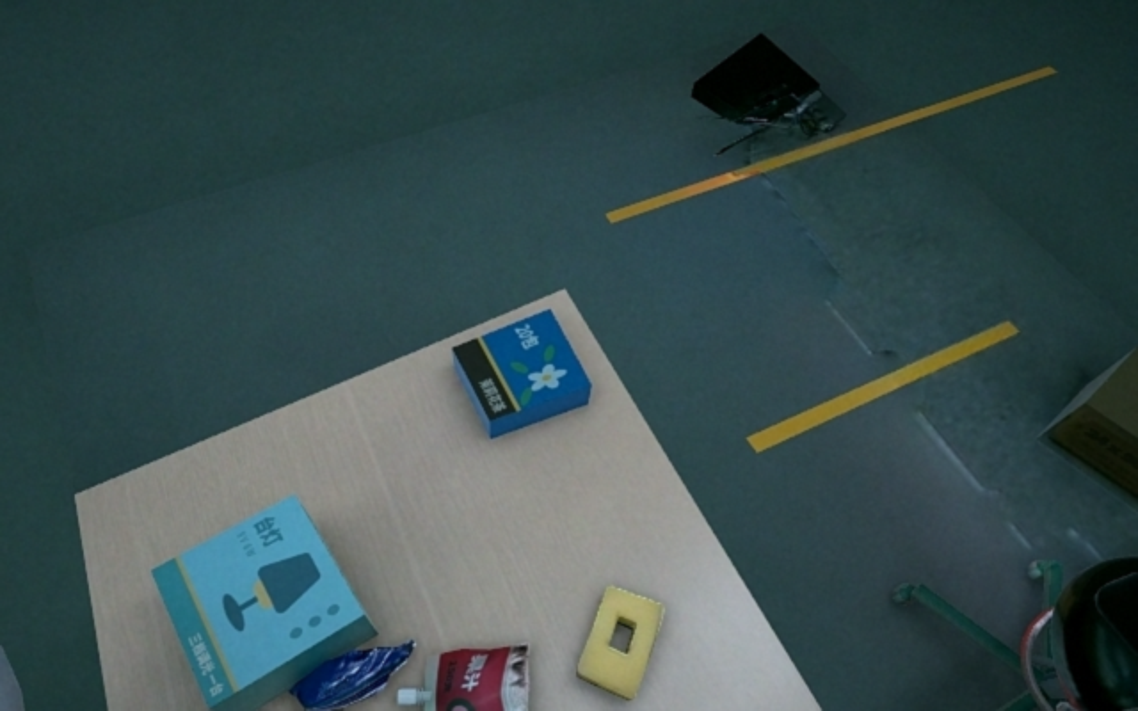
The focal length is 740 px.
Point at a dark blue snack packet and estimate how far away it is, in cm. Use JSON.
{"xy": [352, 672], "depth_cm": 74.1}
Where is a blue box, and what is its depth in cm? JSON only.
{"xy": [527, 372], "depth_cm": 91.9}
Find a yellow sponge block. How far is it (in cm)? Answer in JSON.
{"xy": [616, 601], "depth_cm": 80.0}
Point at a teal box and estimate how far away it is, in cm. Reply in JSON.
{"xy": [249, 594], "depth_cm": 71.7}
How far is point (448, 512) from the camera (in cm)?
86.9
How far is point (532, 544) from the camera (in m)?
0.856
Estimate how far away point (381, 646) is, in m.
0.787
